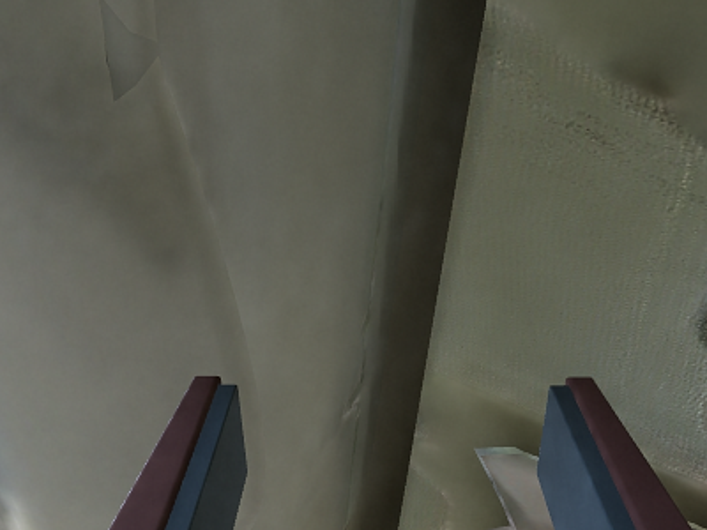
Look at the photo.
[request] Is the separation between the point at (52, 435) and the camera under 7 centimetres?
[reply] No
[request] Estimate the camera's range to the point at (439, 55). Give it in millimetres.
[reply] It's about 292 millimetres away.
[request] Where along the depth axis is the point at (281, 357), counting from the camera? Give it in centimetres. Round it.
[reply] Somewhere near 22 centimetres.
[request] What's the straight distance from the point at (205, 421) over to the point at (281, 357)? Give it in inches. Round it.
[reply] 5 inches or so.
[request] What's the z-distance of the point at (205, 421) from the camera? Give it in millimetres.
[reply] The camera is 96 millimetres from the point at (205, 421).
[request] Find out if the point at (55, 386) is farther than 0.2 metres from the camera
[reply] No
